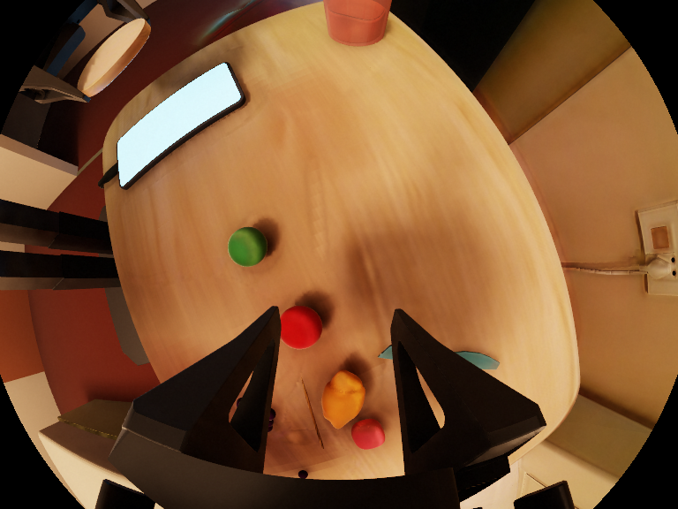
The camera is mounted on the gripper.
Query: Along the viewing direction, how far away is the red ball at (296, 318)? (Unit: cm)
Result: 14.8 cm or so.
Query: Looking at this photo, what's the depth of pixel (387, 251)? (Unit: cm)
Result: That's 17.6 cm.
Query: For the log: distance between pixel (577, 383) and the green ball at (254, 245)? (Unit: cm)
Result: It's about 36.4 cm.
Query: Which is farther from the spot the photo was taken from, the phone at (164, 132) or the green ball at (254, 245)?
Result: The phone is deeper.
